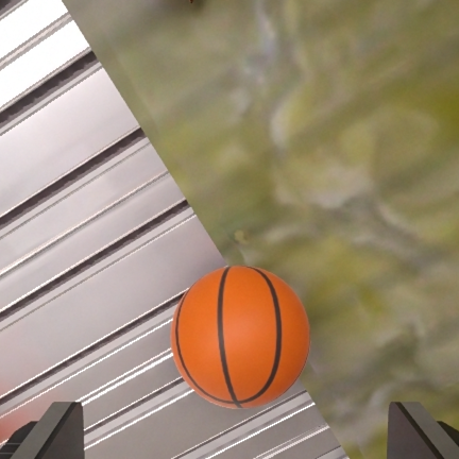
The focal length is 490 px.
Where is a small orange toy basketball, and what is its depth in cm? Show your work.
Pixel: (247, 318)
Endpoints: (240, 265), (240, 409)
Span in the image = 409 − 265 = 144 px
Actual span ≈ 5.8 cm
Depth = focal length × actual span ÷ span in the image = 490 × 5.8 ÷ 144 = 19.7 cm
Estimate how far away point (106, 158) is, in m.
0.238
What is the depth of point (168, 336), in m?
0.254
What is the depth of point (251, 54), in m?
0.218
